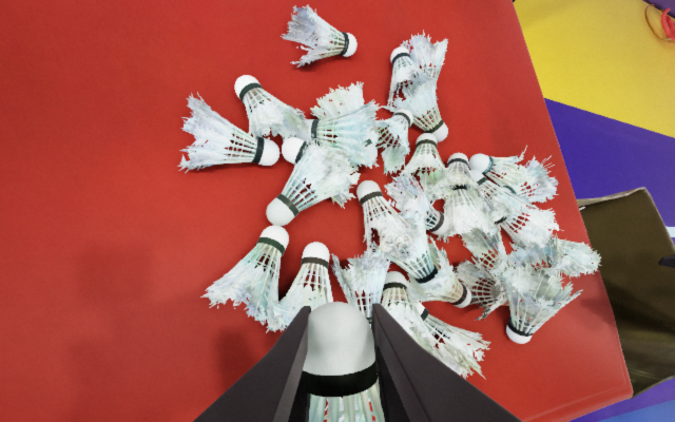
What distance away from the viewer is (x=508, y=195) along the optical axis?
380mm

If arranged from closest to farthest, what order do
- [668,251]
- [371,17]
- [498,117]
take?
1. [371,17]
2. [498,117]
3. [668,251]

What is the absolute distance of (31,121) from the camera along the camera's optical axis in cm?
23.7

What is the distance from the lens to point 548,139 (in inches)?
19.84

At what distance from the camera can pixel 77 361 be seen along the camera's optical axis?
209mm

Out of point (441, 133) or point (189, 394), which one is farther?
point (441, 133)

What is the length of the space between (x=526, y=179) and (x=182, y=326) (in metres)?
0.435

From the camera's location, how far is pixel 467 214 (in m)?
0.332

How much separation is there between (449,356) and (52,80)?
0.428 m

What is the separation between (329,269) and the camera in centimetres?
29.6

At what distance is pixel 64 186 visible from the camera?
0.234m

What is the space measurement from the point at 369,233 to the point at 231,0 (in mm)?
313

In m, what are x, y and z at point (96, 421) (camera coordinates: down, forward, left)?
(0.147, 0.204, 0.168)

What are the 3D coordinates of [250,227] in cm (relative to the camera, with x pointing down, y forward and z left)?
(1.6, 27.9, 8.3)

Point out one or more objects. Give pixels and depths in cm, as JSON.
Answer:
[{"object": "white shuttlecock", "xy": [345, 345], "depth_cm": 9.0}]

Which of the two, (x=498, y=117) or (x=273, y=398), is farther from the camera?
(x=498, y=117)

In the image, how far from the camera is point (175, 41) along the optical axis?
0.989 ft

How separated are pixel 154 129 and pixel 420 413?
0.306 meters
